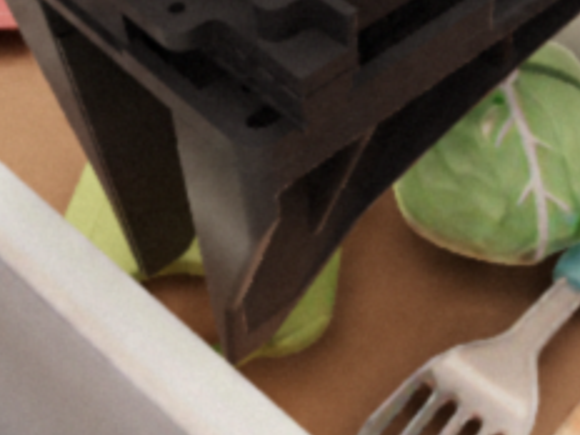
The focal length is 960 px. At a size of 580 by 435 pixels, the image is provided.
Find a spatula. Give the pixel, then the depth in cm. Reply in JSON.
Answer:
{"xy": [483, 388], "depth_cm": 21.7}

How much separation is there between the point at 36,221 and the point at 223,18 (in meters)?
0.065

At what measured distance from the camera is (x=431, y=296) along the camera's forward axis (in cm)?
25.6

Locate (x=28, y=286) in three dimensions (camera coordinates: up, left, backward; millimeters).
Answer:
(-12, 45, -170)

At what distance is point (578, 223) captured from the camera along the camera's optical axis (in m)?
0.234

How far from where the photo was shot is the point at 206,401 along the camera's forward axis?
0.156 meters

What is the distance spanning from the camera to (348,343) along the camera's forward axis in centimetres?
24.5

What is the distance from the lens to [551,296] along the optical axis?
0.240m

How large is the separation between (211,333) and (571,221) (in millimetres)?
94

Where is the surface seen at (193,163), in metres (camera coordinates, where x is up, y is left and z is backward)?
(0.008, 0.015, -0.150)

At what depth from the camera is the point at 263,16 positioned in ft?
0.406

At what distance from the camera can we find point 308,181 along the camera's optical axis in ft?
0.577

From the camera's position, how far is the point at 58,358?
18.3cm
